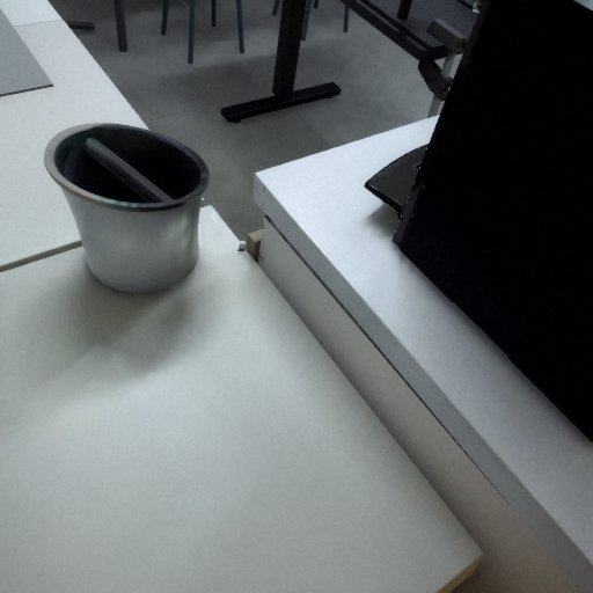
What distance separates the silver knock box located at x=130, y=168 from the camera? (in meters) Tell me briefly. -> Somewhere near 0.676 metres.
Estimate the real-world distance between the silver knock box located at x=130, y=168 and the point at x=178, y=285. (in meters) Tell me briefly. -> About 0.166 metres.
Give the 3D distance separating the point at x=119, y=190 and the point at x=306, y=70. (in meters) Tell me briefly. -> Approximately 1.999 metres.
Say the depth of the point at x=306, y=70. (in meters) Answer in a sentence. -> It's about 2.550 metres away.
Can you tell how far the point at x=119, y=190 is from the camera? (in meters) Tell me briefly. -> Roughly 0.775 metres from the viewpoint.
How far is the point at x=371, y=356 located from the point at x=525, y=104? (in meters) Answer in a sentence. -> It's about 0.310 metres.
